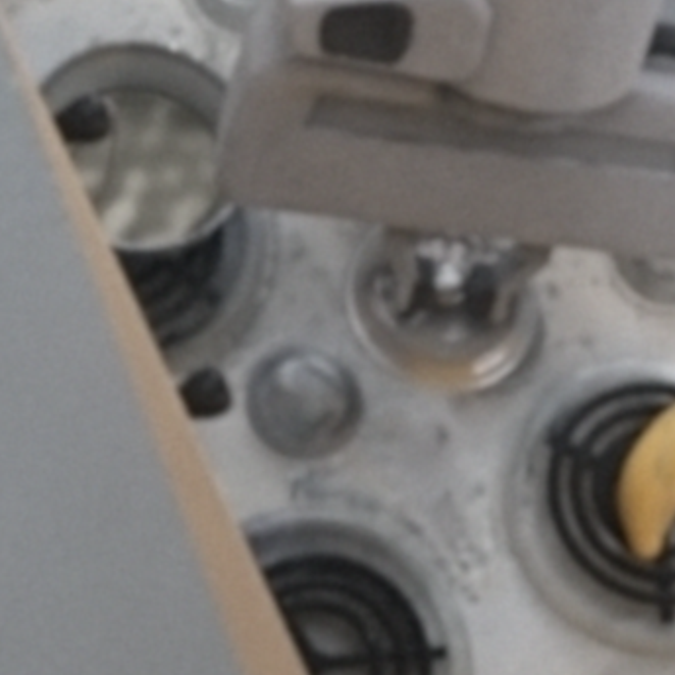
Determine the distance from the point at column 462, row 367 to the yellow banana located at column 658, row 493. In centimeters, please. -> ~9.5 centimeters
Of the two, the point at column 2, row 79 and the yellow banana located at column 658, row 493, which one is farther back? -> The yellow banana located at column 658, row 493 is farther.
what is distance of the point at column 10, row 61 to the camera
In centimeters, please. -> Maybe 49.5 centimeters.
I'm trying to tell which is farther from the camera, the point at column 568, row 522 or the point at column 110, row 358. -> The point at column 568, row 522 is the farther one.
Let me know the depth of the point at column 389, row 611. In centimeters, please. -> The point at column 389, row 611 sits about 66.4 centimeters away.
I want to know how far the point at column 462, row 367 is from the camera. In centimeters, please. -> Approximately 67.0 centimeters.
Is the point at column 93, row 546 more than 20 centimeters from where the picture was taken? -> Yes.
